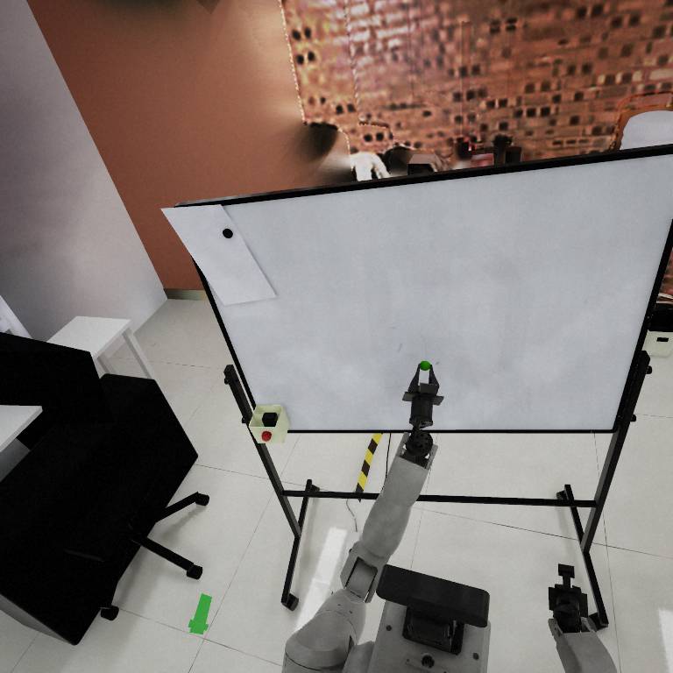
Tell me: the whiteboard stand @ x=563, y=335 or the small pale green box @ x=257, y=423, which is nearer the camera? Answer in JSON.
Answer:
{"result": "whiteboard stand"}
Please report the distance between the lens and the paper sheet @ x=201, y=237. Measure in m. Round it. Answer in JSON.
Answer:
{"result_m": 1.2}
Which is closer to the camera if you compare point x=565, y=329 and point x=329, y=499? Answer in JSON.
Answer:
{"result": "point x=565, y=329"}
